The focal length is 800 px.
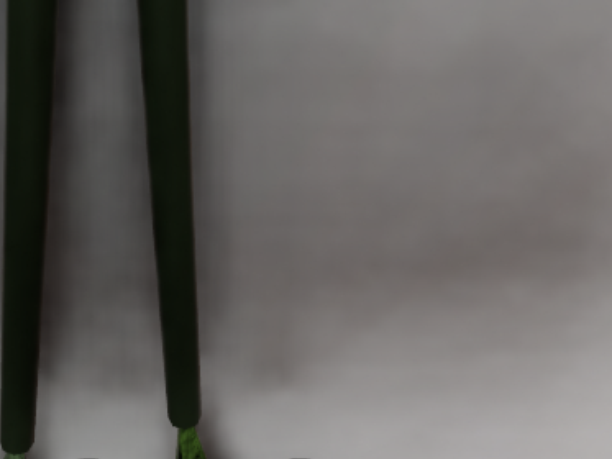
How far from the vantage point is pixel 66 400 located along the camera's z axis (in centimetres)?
11.8

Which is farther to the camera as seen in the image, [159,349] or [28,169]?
[159,349]

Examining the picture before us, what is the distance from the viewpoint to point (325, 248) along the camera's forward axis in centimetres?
10.4

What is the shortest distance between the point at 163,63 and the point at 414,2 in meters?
0.027

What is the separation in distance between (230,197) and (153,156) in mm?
18

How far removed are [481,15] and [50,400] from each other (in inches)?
3.20

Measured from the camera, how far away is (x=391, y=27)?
0.276 ft

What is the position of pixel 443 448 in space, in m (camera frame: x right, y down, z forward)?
(0.024, 0.038, 0.140)

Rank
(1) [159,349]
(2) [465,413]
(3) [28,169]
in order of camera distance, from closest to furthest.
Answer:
(3) [28,169] < (1) [159,349] < (2) [465,413]

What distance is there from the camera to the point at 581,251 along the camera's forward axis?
0.364 feet

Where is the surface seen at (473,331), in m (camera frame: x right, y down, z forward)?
(0.025, 0.015, 0.120)

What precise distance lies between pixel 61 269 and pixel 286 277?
2.9cm

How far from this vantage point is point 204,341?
0.372 feet

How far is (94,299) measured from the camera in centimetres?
10.5

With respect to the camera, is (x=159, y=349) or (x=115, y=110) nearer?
(x=115, y=110)

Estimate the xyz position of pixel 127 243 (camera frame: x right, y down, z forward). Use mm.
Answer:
(-22, 2, 99)

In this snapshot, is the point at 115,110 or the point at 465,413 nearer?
the point at 115,110

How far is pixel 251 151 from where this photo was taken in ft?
0.303

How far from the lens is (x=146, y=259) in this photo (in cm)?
10.1

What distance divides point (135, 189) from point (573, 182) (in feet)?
0.179

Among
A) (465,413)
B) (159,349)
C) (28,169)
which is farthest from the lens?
(465,413)

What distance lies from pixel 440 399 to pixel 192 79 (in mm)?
71

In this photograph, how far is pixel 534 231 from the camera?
107 mm
